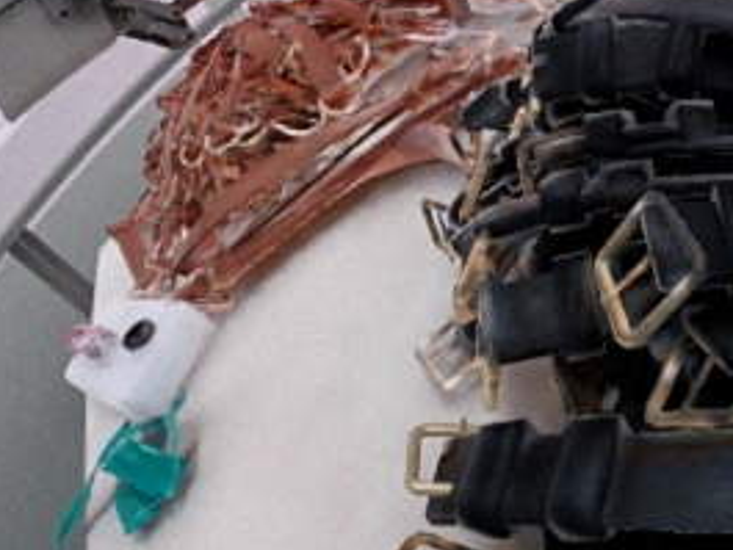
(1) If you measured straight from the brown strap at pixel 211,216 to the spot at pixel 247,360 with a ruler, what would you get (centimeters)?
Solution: Roughly 10.8 centimeters.
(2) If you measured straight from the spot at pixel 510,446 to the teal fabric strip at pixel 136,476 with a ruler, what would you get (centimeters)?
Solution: Roughly 21.9 centimeters.
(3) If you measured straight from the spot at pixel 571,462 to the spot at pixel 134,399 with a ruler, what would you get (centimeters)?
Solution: Roughly 28.6 centimeters.
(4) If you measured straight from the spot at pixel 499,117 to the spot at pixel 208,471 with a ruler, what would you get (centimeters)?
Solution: Roughly 19.7 centimeters.
